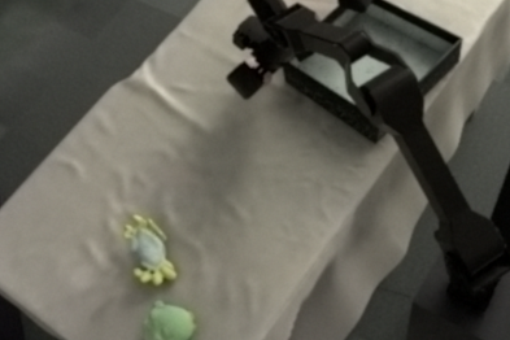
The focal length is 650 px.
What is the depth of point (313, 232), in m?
1.189
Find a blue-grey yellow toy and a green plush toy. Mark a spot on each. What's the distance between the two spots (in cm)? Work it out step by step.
Blue-grey yellow toy: pixel (152, 260), depth ≈ 116.8 cm
Green plush toy: pixel (178, 335), depth ≈ 108.5 cm
Offset across the image ≈ 12.8 cm
Depth offset = 116.8 − 108.5 = 8.3 cm
Total distance = √(offset across the image² + depth offset²) = √(12.8² + 8.3²) = 15.3 cm
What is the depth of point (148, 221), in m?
1.202
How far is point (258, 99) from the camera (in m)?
1.367
